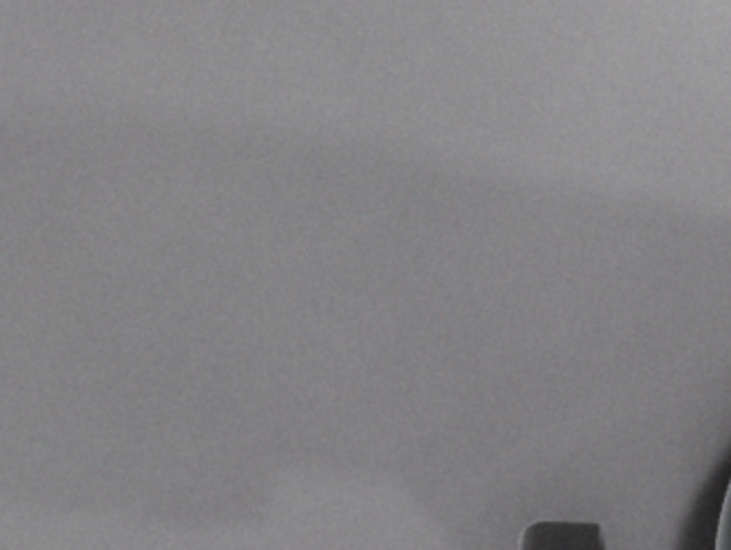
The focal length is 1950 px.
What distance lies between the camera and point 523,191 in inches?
7.34

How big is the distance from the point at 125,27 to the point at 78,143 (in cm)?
1.2

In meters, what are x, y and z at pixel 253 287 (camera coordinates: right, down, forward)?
(-0.011, 0.001, 0.192)

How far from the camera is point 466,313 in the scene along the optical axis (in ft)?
0.625

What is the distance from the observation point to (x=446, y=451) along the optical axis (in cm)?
19.5

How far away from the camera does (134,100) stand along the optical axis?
0.188 metres

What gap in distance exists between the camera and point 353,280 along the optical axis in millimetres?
191

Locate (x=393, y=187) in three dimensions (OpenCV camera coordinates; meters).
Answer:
(0.003, -0.008, 0.188)

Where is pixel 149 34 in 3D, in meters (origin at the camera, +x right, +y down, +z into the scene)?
(-0.020, -0.023, 0.186)

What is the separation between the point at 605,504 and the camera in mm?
195

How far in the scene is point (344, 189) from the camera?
0.188 m

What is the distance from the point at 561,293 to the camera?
189 millimetres

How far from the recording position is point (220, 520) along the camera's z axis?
0.657 ft

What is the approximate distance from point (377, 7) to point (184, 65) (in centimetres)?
1.9
